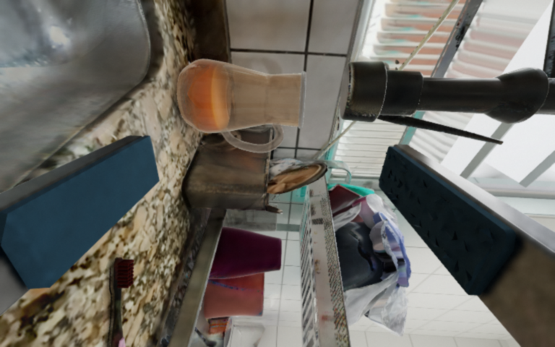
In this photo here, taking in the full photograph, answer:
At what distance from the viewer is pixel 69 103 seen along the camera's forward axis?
0.218m

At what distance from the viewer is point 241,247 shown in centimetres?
38.4

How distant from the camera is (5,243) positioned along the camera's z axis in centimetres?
4.4

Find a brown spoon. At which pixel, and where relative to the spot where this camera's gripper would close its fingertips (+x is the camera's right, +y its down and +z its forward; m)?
[295,179], offset (0.030, 0.013, 0.237)

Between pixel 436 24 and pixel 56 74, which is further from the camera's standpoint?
pixel 436 24

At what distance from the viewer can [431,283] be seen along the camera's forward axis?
0.991 meters

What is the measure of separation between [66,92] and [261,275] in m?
0.389

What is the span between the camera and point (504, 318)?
0.045 meters

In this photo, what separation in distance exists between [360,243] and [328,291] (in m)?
0.131

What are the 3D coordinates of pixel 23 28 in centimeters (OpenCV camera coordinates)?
(-26.3, -15.0, 23.7)

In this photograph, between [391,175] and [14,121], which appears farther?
[14,121]

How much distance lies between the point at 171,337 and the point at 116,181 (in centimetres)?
29.7

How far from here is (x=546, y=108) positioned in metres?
0.179

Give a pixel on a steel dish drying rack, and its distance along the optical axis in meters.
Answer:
(321,217), 0.417 meters

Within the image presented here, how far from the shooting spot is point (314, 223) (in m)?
0.427

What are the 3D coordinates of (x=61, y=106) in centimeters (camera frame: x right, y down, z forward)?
(-20.2, -6.3, 21.4)

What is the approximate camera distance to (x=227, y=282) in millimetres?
421

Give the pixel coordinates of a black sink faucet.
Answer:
[412,91]

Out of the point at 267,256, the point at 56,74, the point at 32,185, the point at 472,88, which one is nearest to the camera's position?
the point at 32,185

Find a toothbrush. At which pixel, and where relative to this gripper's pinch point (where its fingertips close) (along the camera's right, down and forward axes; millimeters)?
(119,269), offset (-139, 91, 112)

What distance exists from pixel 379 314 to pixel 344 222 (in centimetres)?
15.7

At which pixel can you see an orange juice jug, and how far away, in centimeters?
[241, 92], 30.3 centimeters
